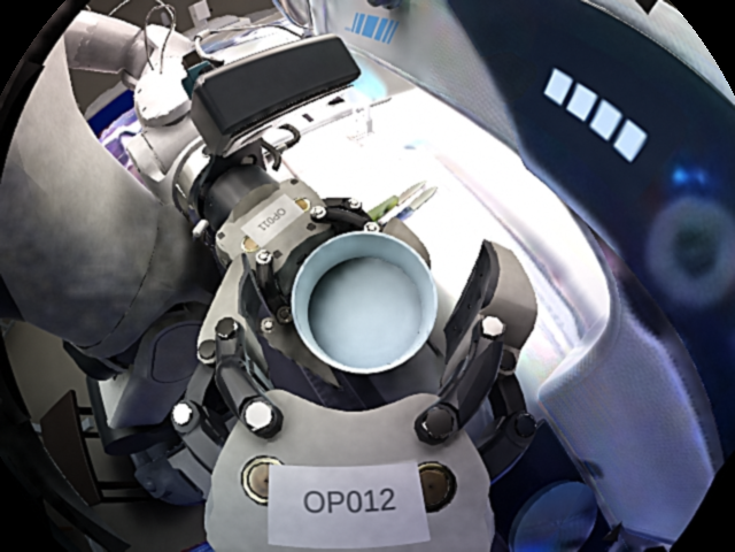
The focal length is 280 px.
> Find which of point x=291, y=70 and point x=136, y=94 is closer to the robot's fingertips. Format: JSON
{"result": "point x=291, y=70"}
> left or right for point x=163, y=329
Format: JSON
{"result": "left"}
> How far in front of the end effector tip, along its axis, is point x=163, y=329? I need it in centimetres. Format: JSON
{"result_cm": 4.3}
